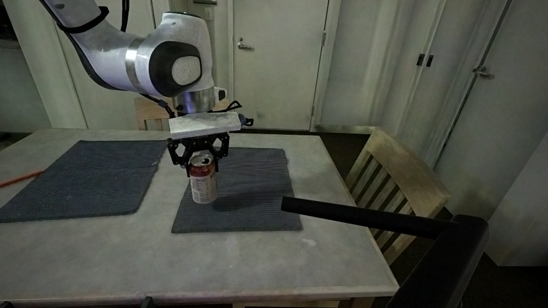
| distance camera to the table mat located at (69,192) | 71.0 cm |
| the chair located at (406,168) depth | 76.7 cm |
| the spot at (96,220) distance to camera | 63.1 cm |
